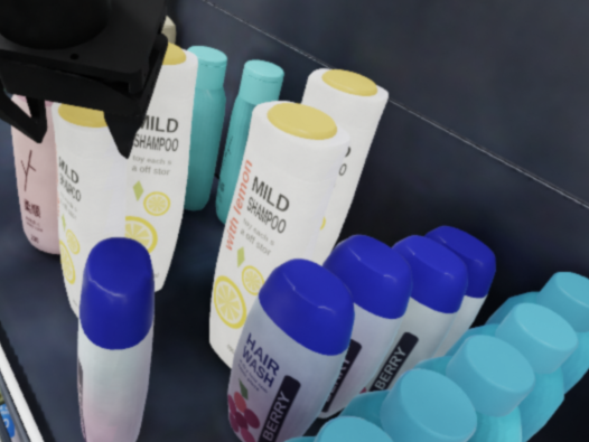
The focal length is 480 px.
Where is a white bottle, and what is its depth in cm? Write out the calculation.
Position in the image: (286, 374)
Edges: (232, 361), (323, 406)
Apparent span = √((323 − 232)² + (406 − 361)²) = 102 px
Actual span ≈ 6.5 cm
Distance from the camera = focal length × actual span / apparent span = 480 × 6.5 / 102 = 30.6 cm
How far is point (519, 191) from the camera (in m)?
0.34
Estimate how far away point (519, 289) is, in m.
0.36
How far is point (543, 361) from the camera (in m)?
0.25
